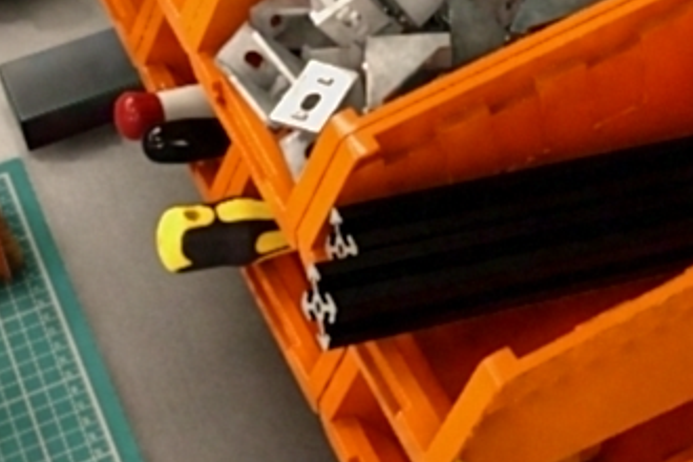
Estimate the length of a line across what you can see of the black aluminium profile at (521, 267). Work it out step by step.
True span ≈ 2.7 cm
Edges: (513, 222), (529, 304)
Span in pixels = √((529 - 513)² + (304 - 222)²) = 84 px
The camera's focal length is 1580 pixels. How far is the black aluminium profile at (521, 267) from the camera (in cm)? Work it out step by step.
Distance = focal length · true span / span in pixels = 1580 · 2.7 / 84 = 50.8 cm
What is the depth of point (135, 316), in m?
0.823
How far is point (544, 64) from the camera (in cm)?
52.0
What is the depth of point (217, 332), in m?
0.814
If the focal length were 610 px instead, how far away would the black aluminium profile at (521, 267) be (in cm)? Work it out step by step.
Distance = focal length · true span / span in pixels = 610 · 2.7 / 84 = 19.6 cm
